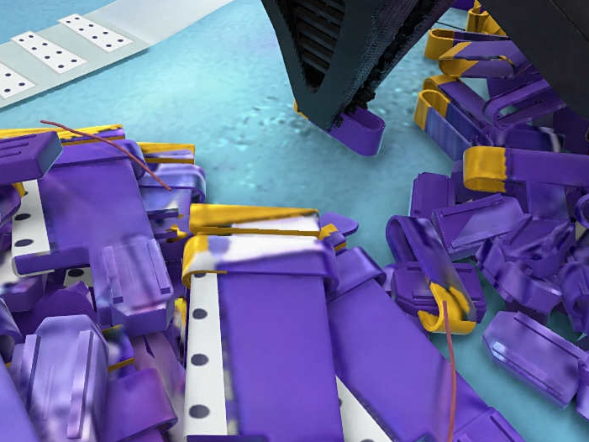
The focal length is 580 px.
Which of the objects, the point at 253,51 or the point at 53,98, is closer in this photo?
the point at 53,98

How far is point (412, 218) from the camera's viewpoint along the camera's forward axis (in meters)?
0.18

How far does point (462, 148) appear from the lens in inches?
8.19

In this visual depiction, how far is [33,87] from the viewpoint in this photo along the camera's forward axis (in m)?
0.23

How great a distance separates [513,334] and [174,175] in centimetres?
11.0

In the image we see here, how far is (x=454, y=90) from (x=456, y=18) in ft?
0.29

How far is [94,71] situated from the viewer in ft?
0.82

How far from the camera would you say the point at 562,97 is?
0.378 feet

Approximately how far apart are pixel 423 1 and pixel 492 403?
0.363 ft

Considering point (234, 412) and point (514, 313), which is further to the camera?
point (514, 313)

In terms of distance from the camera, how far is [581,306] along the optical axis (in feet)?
0.50

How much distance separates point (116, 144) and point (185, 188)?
0.089ft

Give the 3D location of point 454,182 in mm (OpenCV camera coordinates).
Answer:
(52, -13, 194)

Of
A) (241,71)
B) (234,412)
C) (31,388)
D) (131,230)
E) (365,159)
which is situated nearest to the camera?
(31,388)

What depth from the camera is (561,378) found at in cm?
14.6

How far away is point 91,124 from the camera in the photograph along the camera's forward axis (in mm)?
222

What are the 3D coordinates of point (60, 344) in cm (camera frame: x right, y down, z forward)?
(-4.3, 2.3, 10.6)
